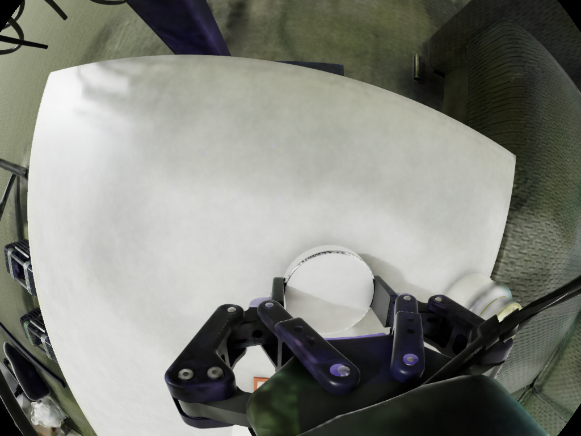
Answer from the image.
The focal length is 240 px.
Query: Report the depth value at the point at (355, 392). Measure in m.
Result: About 0.059 metres
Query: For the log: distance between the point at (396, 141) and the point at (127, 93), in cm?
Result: About 23.2 centimetres
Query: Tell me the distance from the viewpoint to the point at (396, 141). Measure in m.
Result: About 0.165 metres
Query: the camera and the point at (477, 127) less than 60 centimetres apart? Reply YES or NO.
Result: YES
